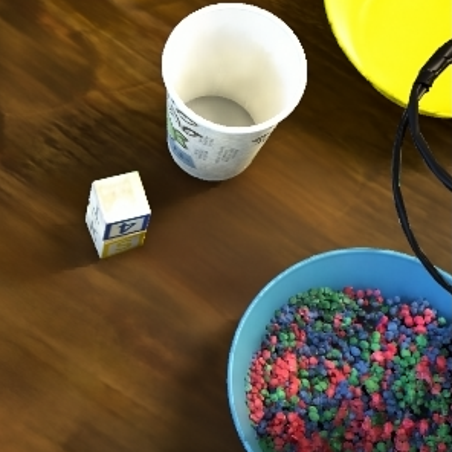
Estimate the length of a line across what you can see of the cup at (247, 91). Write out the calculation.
Real span ≈ 8.4 cm
Edge pixels: (166, 91), (303, 91)
Apparent span = 303 − 166 = 137 px
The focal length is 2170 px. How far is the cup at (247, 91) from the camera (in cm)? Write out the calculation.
Distance from the camera = focal length × real span / apparent span = 2170 × 8.4 / 137 = 133.1 cm
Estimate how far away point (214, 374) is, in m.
1.37
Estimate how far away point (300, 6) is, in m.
1.47
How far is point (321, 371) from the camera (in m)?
1.33
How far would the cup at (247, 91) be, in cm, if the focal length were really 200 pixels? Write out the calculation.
Distance from the camera = focal length × real span / apparent span = 200 × 8.4 / 137 = 12.3 cm
